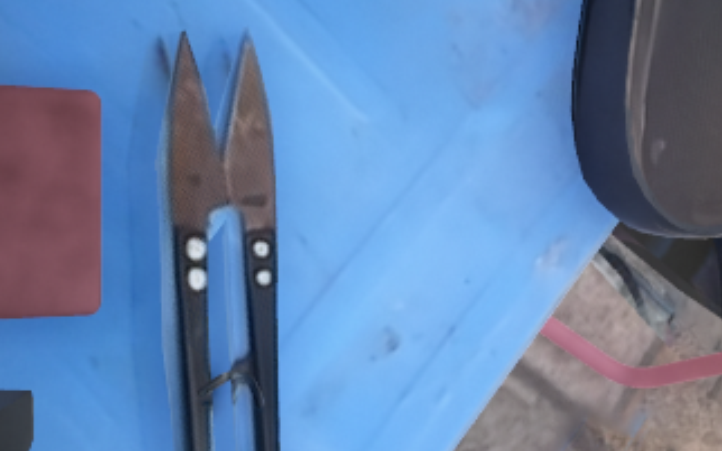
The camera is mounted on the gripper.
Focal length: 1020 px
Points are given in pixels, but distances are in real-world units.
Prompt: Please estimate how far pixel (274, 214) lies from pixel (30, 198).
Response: 0.06 meters.

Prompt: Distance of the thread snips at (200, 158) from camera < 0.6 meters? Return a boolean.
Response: True

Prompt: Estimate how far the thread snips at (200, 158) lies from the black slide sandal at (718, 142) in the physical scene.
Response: 0.16 meters.

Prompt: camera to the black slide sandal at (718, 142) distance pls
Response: 0.31 meters.

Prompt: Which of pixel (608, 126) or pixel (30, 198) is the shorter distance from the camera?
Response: Pixel (30, 198).

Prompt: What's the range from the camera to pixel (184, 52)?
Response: 0.25 meters.

